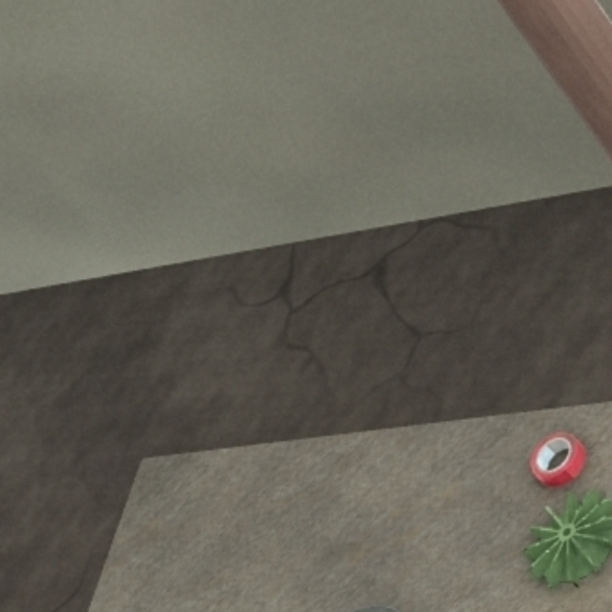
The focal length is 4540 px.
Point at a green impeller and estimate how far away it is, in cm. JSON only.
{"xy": [574, 534], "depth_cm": 457.4}
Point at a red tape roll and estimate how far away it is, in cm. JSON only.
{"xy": [578, 456], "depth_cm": 463.7}
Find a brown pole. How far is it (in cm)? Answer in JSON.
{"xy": [611, 120], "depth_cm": 333.9}
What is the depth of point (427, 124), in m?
5.811
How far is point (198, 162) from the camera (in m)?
6.024
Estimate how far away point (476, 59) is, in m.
5.657
